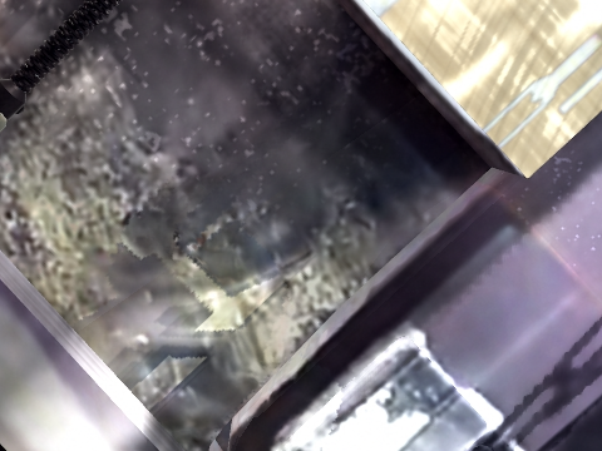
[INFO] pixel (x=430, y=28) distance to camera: 9.6 in
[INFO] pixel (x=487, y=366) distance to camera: 12.2 in
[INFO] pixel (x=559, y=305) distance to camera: 12.1 in
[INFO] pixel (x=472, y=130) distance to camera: 10.5 in
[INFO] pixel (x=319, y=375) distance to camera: 12.2 in
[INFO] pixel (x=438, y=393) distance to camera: 12.2 in
